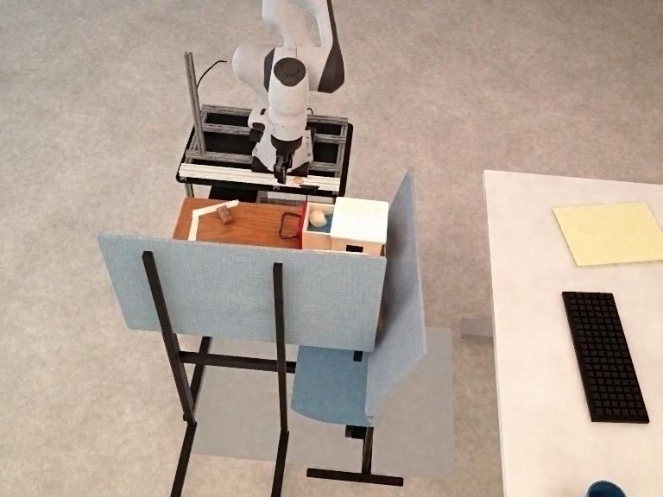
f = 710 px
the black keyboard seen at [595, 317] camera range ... 1.77 meters
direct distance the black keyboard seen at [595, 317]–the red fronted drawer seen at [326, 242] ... 0.72 meters
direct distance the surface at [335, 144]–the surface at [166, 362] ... 0.97 meters
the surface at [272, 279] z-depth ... 1.69 meters
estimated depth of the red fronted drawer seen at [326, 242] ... 1.93 meters
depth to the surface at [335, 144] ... 2.30 meters
